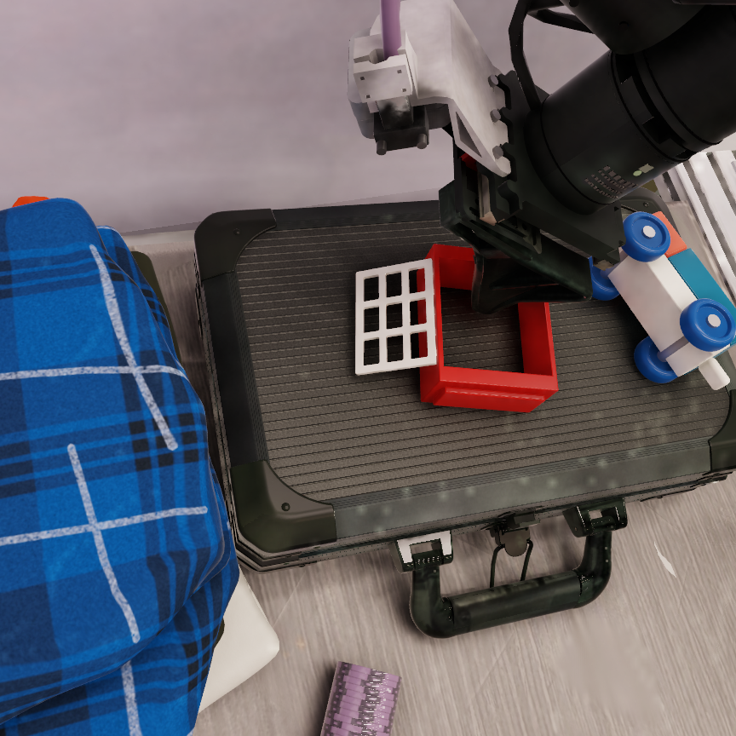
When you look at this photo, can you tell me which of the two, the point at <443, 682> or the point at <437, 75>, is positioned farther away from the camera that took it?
The point at <443, 682>.

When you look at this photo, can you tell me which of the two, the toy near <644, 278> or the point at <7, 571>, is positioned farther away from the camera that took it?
The toy near <644, 278>.

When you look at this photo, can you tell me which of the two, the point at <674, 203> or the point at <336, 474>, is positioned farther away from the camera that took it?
The point at <674, 203>.

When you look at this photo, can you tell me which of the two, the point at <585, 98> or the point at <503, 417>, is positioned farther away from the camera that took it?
The point at <503, 417>.

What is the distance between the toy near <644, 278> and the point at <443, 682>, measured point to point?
Somewhere around 27.8 centimetres.

